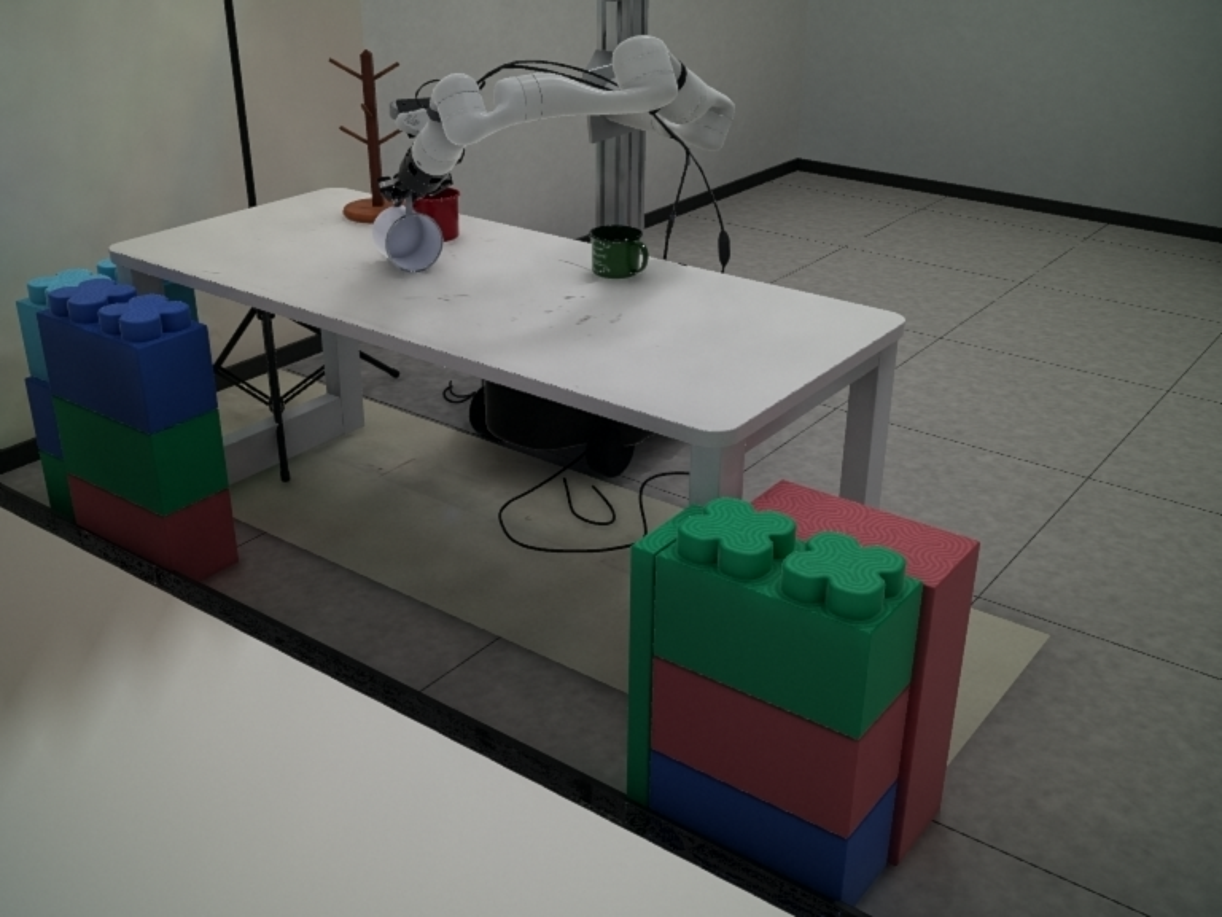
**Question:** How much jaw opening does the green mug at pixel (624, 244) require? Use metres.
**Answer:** 0.10

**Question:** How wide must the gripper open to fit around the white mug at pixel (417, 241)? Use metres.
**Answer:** 0.13

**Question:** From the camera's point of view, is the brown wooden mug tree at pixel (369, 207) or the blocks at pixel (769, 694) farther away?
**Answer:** brown wooden mug tree

